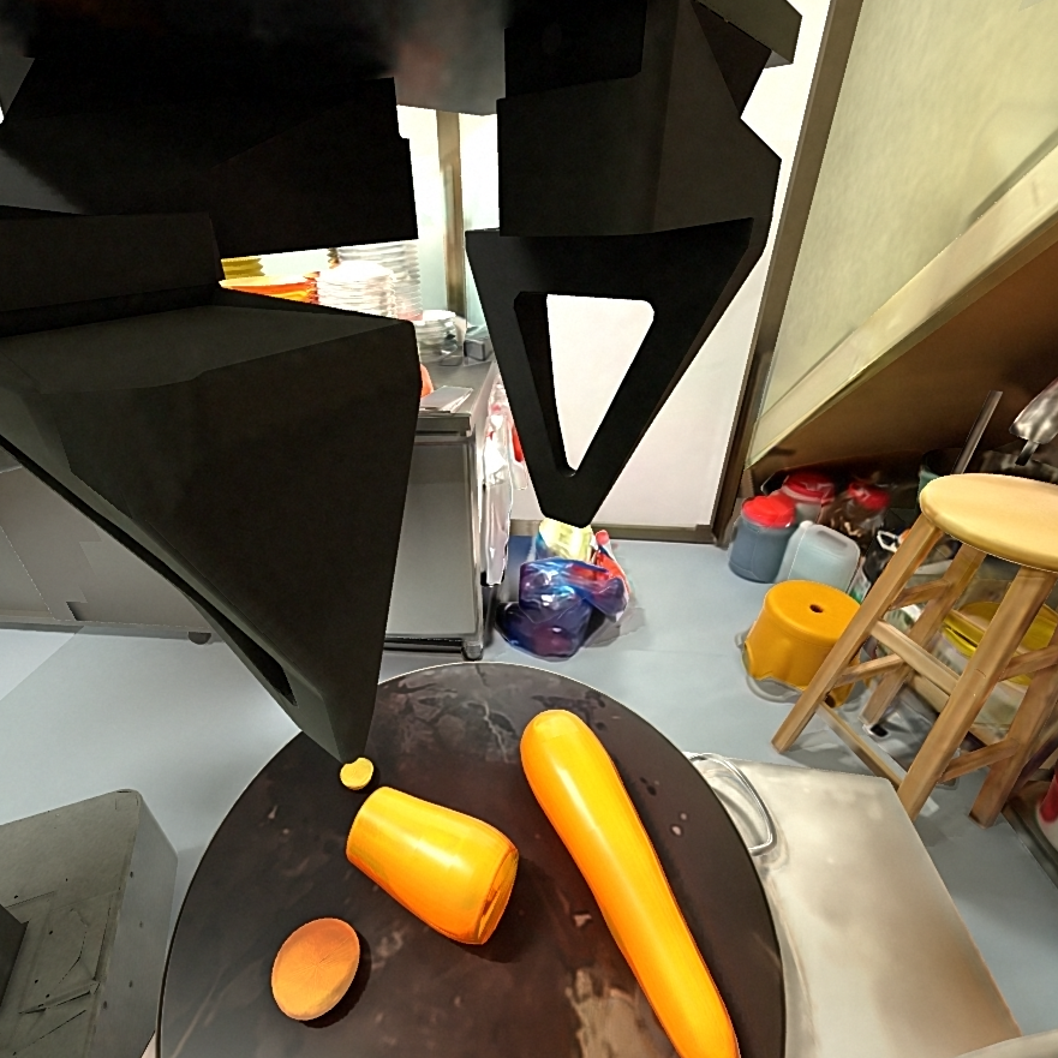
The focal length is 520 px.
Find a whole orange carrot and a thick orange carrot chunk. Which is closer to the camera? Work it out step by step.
Whole orange carrot: at (587, 787), depth: about 32.2 cm
Thick orange carrot chunk: at (444, 888), depth: about 27.8 cm
Depths: 27.8 < 32.2
Answer: thick orange carrot chunk
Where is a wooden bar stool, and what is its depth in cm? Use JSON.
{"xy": [974, 507], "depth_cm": 83.4}
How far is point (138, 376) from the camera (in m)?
0.025
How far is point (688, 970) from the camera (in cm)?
25.7
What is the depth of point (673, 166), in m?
0.064
